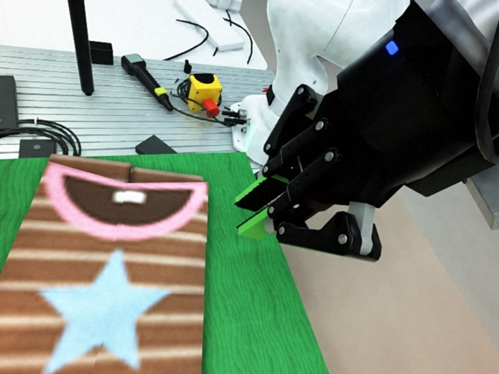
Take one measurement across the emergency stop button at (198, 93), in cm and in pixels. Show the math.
Real span ≈ 8.8 cm
Edges: (185, 92), (219, 95)
Span in the image = sqrt((219 - 185)^2 + (95 - 92)^2) = 34 px
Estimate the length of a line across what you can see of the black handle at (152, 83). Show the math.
Real span ≈ 16.4 cm
Edges: (124, 55), (169, 100)
Span in the image = sqrt((169 - 124)^2 + (100 - 55)^2) = 64 px
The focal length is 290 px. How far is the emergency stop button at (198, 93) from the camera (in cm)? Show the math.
Depth = focal length * real span / span in the image = 290 * 8.8 / 34 = 75.1 cm
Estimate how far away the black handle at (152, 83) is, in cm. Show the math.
Depth = focal length * real span / span in the image = 290 * 16.4 / 64 = 74.3 cm
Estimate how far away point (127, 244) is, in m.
0.264
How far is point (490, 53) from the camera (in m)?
0.093
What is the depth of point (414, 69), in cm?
11.9
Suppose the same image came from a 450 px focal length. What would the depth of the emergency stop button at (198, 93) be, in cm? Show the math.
Depth = focal length * real span / span in the image = 450 * 8.8 / 34 = 116.5 cm
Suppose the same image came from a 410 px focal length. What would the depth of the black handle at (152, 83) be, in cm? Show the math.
Depth = focal length * real span / span in the image = 410 * 16.4 / 64 = 105.1 cm
